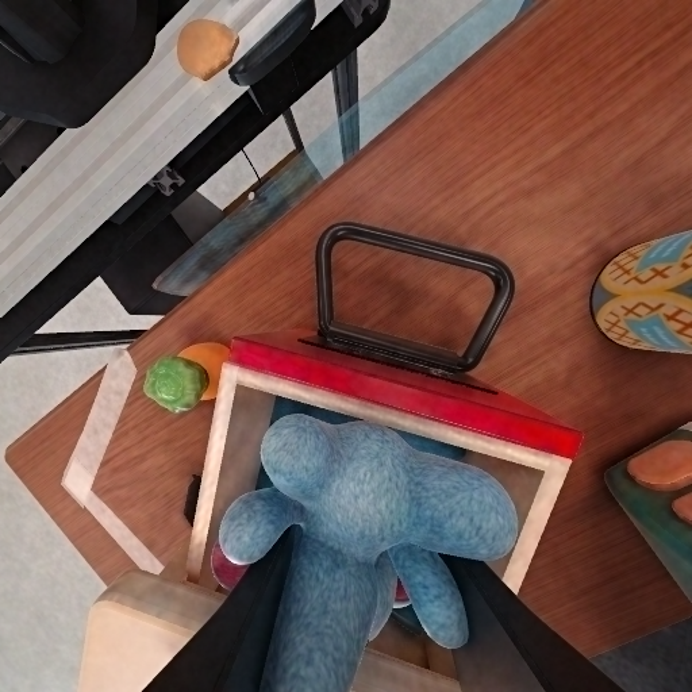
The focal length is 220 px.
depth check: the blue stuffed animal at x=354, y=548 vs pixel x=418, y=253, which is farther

Pixel x=418, y=253 is further.

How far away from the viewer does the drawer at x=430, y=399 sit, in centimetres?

About 6.8 centimeters.

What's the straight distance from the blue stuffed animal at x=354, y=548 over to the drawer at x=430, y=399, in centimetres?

~4.2 centimeters

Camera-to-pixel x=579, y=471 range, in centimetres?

I'd say 14.9 centimeters.

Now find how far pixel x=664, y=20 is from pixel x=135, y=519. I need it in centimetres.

It comes to 47.1 centimeters.

